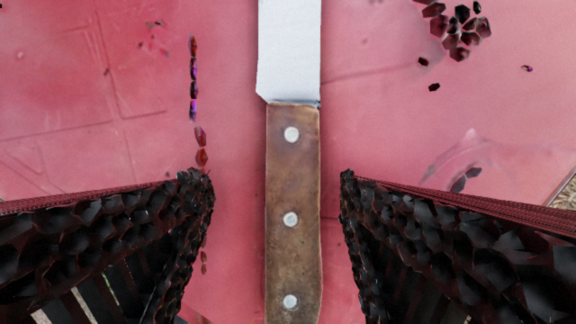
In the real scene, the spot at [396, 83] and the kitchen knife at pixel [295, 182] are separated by 3 in, point to point.
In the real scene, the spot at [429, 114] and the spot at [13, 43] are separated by 8 in, point to point.
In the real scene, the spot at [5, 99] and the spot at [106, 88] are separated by 2 in, point to point.
